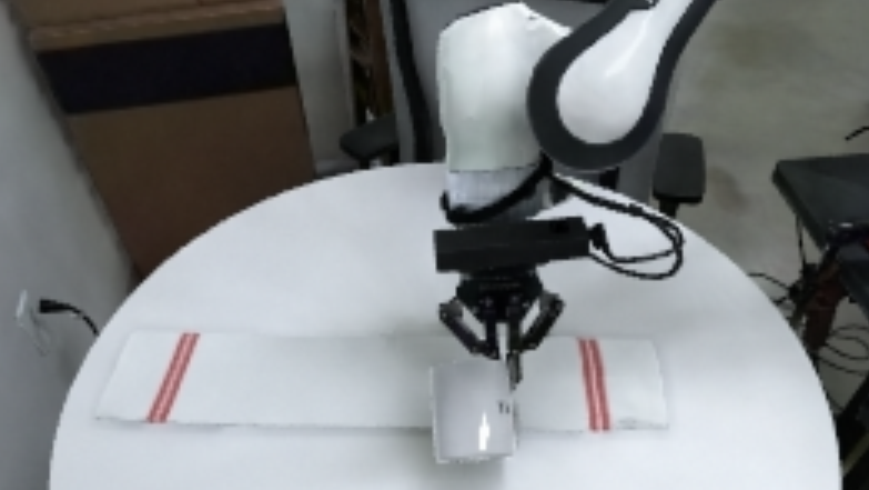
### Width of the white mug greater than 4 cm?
yep

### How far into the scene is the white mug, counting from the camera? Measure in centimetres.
65.8

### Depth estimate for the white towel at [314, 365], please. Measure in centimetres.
84.3

